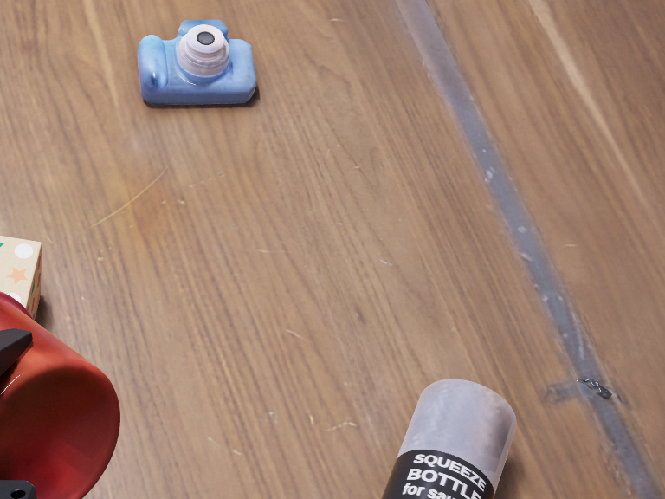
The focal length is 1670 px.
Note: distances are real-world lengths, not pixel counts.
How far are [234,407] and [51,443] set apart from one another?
12.43 inches

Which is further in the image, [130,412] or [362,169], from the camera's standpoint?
[362,169]

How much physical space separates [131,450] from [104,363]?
6.4 cm

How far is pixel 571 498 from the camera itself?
3.423 ft

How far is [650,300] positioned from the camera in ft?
3.760

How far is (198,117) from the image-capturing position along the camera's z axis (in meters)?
1.183

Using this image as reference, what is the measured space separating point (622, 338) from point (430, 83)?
0.808 feet

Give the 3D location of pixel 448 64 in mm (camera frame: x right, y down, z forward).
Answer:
(87, -138, 1250)

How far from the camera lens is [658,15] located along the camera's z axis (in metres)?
1.316

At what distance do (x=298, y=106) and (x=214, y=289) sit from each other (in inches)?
6.94

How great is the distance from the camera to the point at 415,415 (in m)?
1.014

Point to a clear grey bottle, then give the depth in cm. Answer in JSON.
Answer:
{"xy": [444, 432], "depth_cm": 98.6}

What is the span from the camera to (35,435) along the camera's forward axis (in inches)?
28.69

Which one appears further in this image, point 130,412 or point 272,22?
point 272,22

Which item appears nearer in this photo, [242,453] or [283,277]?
[242,453]

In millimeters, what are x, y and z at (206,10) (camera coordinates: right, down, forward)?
(-94, -179, 1246)

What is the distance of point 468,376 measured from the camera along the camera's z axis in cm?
108.6

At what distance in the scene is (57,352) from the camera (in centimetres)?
73.2
